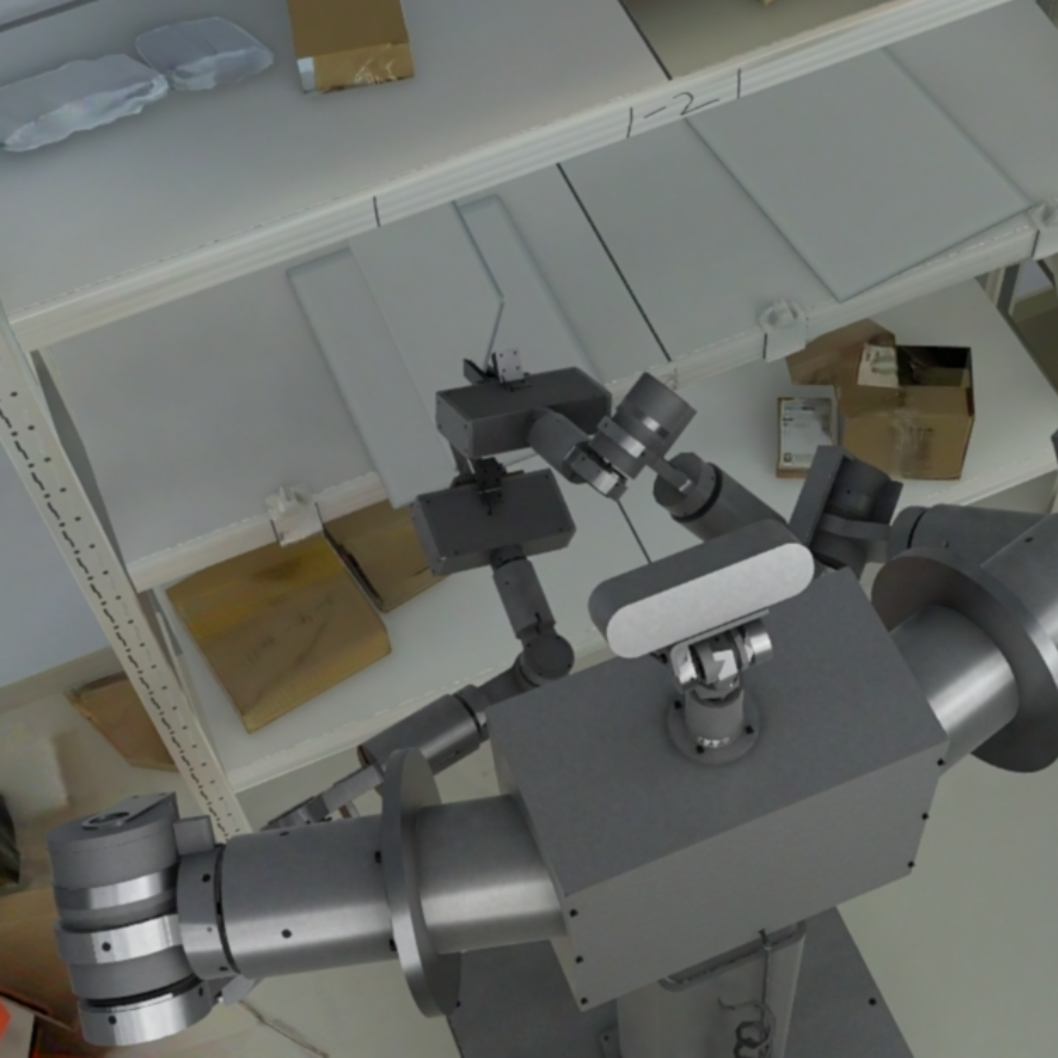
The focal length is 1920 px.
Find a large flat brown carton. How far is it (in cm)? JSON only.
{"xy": [322, 631], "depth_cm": 276.7}
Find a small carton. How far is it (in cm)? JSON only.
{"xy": [333, 24], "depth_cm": 193.1}
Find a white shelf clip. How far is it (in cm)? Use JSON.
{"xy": [1057, 217], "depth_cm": 239.5}
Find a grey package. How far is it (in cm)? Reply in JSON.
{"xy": [25, 120], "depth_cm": 192.0}
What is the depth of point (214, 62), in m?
1.943
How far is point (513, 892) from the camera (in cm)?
150.9
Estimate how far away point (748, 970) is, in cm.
181.0
